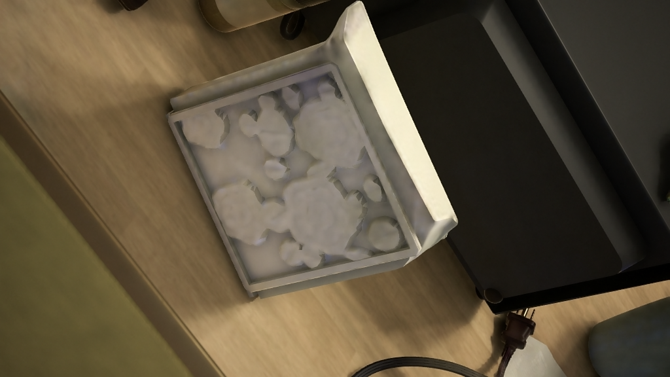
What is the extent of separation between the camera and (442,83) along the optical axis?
126.0cm

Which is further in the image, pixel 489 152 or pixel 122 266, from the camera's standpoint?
pixel 489 152

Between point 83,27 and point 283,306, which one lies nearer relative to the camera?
point 83,27

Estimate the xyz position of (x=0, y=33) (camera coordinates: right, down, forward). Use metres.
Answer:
(-0.214, -0.099, 1.107)

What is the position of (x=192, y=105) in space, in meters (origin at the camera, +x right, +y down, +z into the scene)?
(-0.098, -0.057, 1.193)

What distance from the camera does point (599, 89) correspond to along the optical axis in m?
1.254

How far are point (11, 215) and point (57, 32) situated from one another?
130 mm

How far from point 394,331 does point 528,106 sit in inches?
8.73

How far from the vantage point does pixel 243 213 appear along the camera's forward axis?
1.200 metres

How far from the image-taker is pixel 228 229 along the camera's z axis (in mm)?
1215

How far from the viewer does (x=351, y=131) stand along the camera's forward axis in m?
1.120

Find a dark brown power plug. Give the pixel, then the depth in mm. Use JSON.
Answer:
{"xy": [517, 334], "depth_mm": 1439}

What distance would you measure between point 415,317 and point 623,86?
0.817ft

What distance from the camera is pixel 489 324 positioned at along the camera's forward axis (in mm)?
1445

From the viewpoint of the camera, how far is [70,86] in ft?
3.751

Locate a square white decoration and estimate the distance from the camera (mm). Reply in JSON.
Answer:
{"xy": [300, 187], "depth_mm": 1163}

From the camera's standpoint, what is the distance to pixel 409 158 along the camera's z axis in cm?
111.5

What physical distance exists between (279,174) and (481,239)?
0.232 metres
